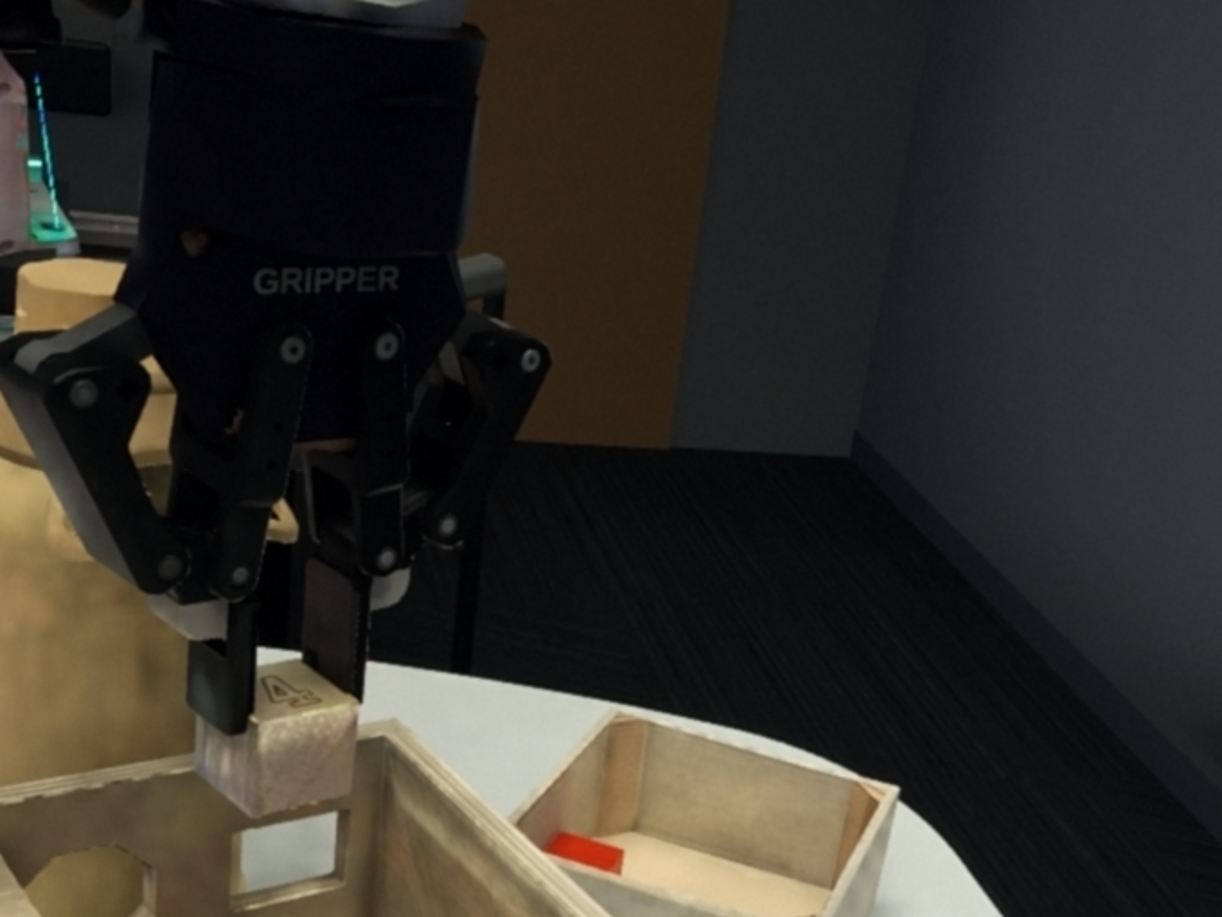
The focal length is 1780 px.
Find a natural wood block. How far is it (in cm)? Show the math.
Position in the image: (297, 766)
Opposite edges: (194, 757), (357, 716)
Size in pixels = sqrt((357 - 194)^2 + (757 - 716)^2) = 168 px
Actual size ≈ 4.4 cm
Distance = focal length * actual size / size in pixels = 1780 * 4.4 / 168 = 46.6 cm
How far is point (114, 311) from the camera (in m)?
0.385
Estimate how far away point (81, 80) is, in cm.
145.2
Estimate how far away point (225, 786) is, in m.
0.454
